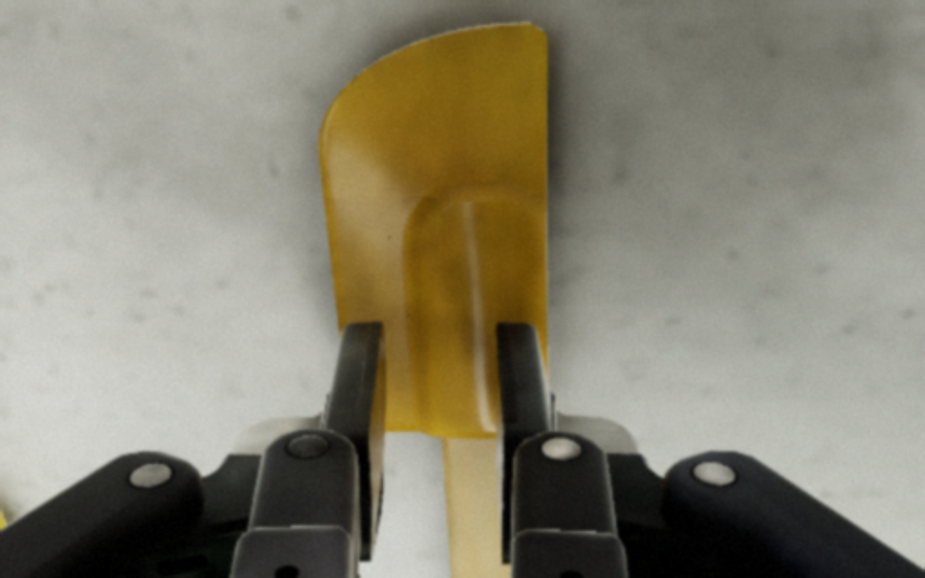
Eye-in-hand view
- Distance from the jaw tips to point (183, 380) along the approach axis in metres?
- 0.013 m from the fingertips.
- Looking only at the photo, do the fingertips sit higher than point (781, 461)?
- Yes.
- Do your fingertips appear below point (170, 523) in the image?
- No.
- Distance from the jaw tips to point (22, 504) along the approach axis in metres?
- 0.013 m from the fingertips.
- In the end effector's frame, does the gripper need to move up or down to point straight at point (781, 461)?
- Go down.
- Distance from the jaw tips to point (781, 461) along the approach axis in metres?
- 0.013 m from the fingertips.
